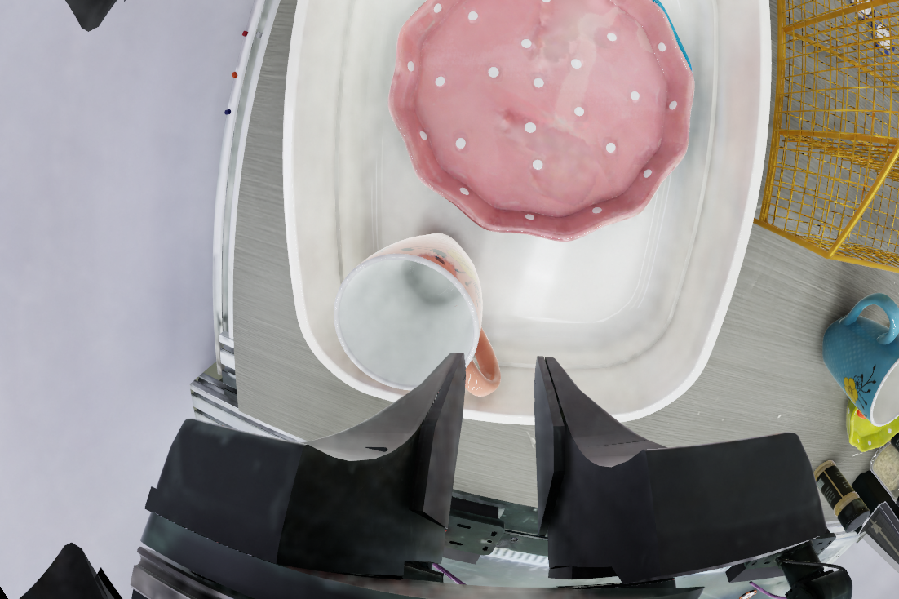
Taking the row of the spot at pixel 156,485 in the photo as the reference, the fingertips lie above it.
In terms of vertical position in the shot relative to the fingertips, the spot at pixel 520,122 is further up.
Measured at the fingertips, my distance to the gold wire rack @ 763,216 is 9 inches.
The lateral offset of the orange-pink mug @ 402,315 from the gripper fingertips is 3 inches left.
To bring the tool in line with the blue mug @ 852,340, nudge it right.
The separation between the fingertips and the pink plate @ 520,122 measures 6 inches.
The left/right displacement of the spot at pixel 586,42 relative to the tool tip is 2 inches right.
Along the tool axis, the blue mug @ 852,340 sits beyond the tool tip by 3 inches.
